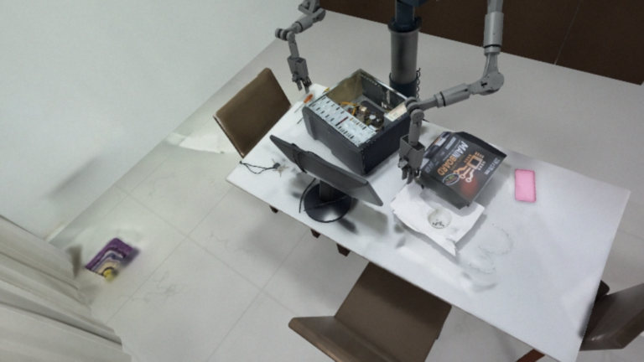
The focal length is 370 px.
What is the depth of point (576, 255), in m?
1.391
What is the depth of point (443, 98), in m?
1.301
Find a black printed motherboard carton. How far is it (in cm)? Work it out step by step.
Pixel: (450, 168)
Opposite edges: (428, 146), (486, 184)
Size in the image = √((486 - 428)² + (184 - 146)²) = 69 px
Physical size ≈ 29.1 cm
Depth = focal length × physical size / size in the image = 370 × 29.1 / 69 = 156.0 cm
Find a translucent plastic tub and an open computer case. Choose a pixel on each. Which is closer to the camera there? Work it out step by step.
Translucent plastic tub: at (445, 219), depth ≈ 151.0 cm
Open computer case: at (377, 145), depth ≈ 166.7 cm
Depths: 151.0 < 166.7
Answer: translucent plastic tub
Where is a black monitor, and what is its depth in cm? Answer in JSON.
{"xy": [319, 204], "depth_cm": 167.6}
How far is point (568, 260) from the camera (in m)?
1.386
